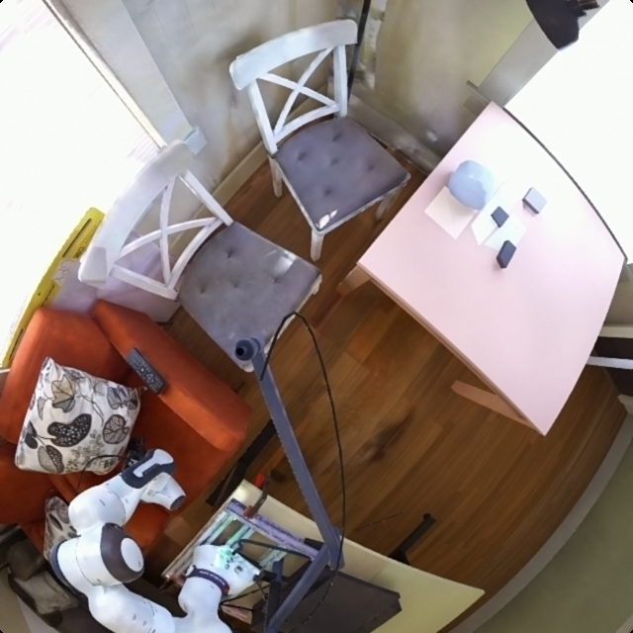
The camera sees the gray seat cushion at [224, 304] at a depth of 40 inches.
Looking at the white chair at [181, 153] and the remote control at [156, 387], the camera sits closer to the white chair.
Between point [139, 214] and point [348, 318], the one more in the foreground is point [139, 214].
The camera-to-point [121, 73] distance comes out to 18 inches.
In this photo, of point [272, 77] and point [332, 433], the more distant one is point [332, 433].
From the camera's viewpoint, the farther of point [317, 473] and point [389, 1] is point [317, 473].
